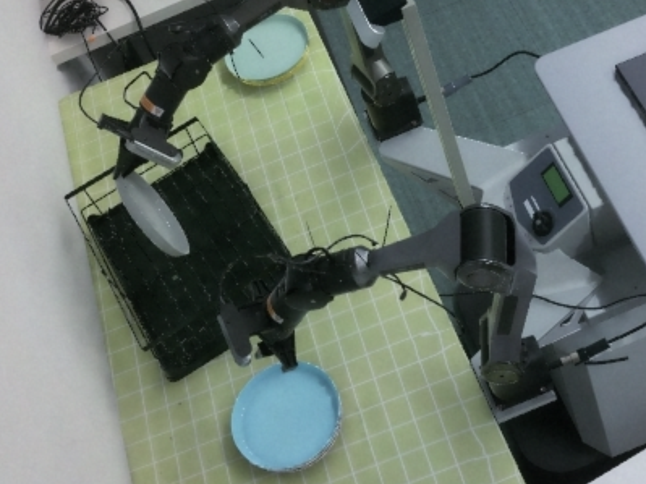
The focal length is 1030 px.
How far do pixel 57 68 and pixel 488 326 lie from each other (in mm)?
1334

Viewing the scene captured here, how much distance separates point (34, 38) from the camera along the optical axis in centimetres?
230.9

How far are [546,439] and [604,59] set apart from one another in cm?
80.6

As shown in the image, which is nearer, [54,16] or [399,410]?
[399,410]

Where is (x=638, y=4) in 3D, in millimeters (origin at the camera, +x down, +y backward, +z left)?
(-691, -2951, -917)

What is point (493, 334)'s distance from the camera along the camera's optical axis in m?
1.45

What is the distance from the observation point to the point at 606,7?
2977 mm

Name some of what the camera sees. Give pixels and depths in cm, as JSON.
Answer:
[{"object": "gray plate", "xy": [154, 216], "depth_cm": 179.7}, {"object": "blue plate", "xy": [264, 428], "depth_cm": 169.5}]

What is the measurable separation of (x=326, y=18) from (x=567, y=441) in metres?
1.66

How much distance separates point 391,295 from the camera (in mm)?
1787

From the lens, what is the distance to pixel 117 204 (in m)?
2.02

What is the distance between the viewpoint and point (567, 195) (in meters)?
1.75

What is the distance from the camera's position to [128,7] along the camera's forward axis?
7.820 ft

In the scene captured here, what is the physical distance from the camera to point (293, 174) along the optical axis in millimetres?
1987

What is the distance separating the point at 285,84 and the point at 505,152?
483mm

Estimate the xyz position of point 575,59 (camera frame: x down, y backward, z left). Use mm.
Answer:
(-335, -1871, -463)

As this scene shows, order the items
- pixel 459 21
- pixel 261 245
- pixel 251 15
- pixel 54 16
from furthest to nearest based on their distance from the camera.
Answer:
pixel 459 21, pixel 54 16, pixel 261 245, pixel 251 15

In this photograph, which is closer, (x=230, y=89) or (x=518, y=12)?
(x=230, y=89)
